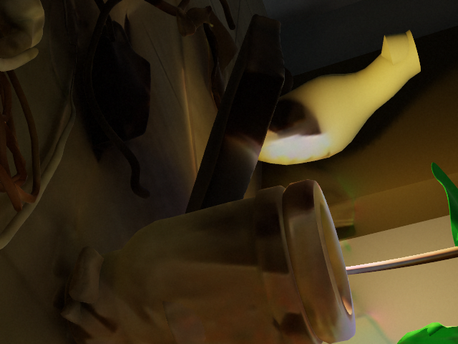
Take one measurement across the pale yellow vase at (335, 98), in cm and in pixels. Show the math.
True span ≈ 9.7 cm
Edge pixels: (322, 75), (356, 133)
Span in the image = √((356 - 322)² + (133 - 75)²) = 67 px
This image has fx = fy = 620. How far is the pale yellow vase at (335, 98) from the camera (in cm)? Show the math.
Depth = focal length · true span / span in the image = 620 · 9.7 / 67 = 89.8 cm
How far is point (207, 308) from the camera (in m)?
0.35
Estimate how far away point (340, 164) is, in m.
1.03
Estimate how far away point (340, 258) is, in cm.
40.2
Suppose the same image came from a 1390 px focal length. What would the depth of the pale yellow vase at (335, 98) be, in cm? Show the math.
Depth = focal length · true span / span in the image = 1390 · 9.7 / 67 = 201.2 cm
